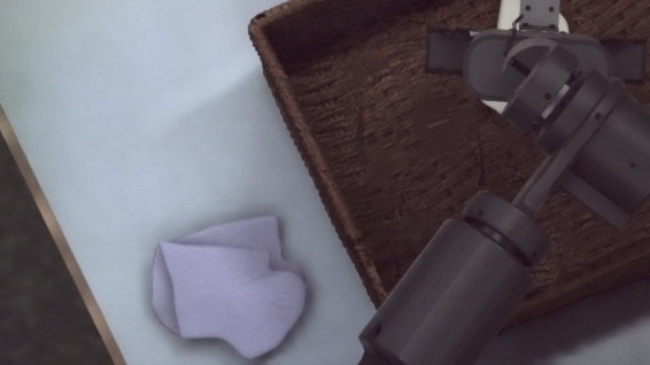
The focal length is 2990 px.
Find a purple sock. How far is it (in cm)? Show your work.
Location: (184, 287)
Edge pixels: (151, 297), (304, 306)
Size in the image = √((304 − 151)² + (306 − 297)²) = 153 px
Actual size ≈ 11.2 cm
Distance = focal length × actual size ÷ size in the image = 2990 × 11.2 ÷ 153 = 218.9 cm
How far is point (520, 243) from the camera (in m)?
1.786
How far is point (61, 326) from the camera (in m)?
2.811
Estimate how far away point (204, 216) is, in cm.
220.3
